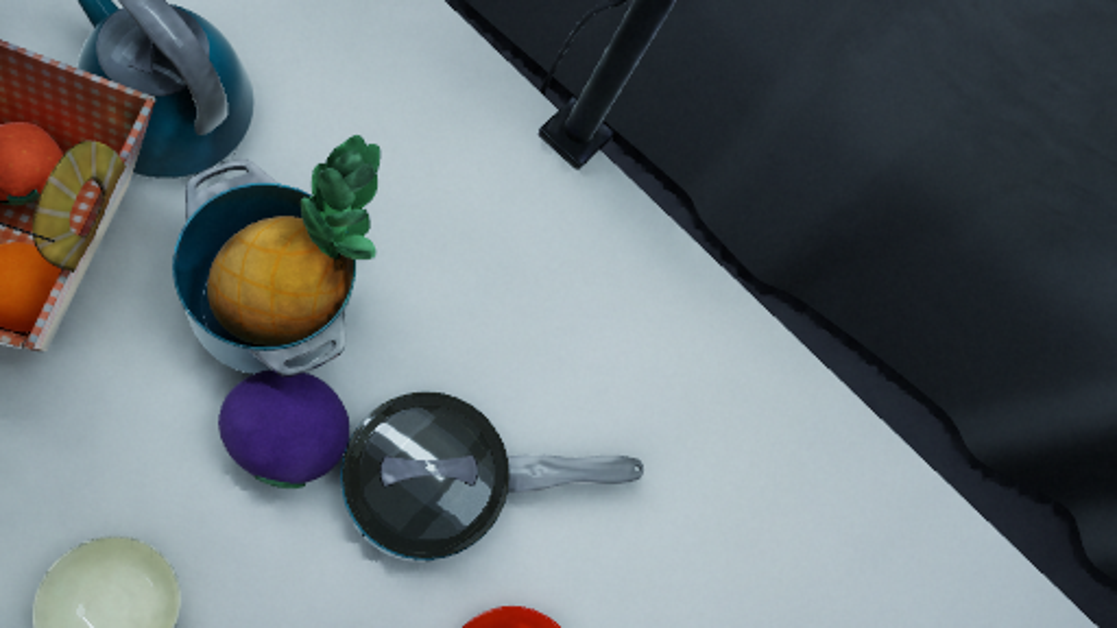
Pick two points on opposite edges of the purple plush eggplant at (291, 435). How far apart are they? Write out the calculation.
Real size ≈ 8.1 cm
Opposite edges: (247, 377), (322, 477)
Apparent size = sqrt((322 - 247)^2 + (477 - 377)^2) = 125 px
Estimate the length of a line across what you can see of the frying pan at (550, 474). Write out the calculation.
Real size ≈ 9.6 cm
Opposite edges: (510, 473), (643, 473)
Apparent size = 643 - 510 = 133 px
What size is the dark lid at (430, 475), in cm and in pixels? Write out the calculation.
Real size ≈ 11.1 cm
Opposite edges: (343, 475), (509, 475)
Apparent size = 509 - 343 = 166 px
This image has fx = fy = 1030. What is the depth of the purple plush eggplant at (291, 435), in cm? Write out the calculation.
Distance = focal length * real size / apparent size = 1030 * 8.1 / 125 = 66.7 cm
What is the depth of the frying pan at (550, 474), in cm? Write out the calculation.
Distance = focal length * real size / apparent size = 1030 * 9.6 / 133 = 74.3 cm
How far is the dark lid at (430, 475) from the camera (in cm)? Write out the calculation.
Distance = focal length * real size / apparent size = 1030 * 11.1 / 166 = 68.9 cm
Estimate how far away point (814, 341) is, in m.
1.696
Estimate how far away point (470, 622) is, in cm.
68.7
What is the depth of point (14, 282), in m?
0.644
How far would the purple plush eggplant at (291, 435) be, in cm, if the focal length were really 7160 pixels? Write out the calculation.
Distance = focal length * real size / apparent size = 7160 * 8.1 / 125 = 464.0 cm
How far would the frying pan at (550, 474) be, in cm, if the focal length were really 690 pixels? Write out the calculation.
Distance = focal length * real size / apparent size = 690 * 9.6 / 133 = 49.8 cm
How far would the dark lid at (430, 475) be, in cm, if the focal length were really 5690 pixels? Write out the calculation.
Distance = focal length * real size / apparent size = 5690 * 11.1 / 166 = 380.5 cm
